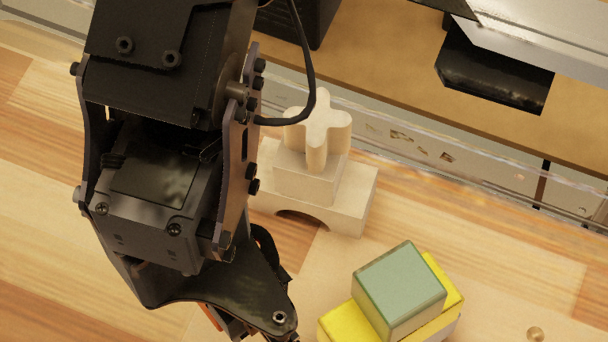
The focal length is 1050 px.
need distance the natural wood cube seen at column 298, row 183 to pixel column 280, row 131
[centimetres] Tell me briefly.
I'd say 7.1 cm.
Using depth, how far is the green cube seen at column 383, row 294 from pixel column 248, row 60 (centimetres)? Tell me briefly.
They're about 17.8 cm apart.
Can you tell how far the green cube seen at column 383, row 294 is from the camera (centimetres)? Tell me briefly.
43.3 cm from the camera.
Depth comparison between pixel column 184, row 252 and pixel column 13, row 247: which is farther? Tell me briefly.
My answer is pixel column 13, row 247.
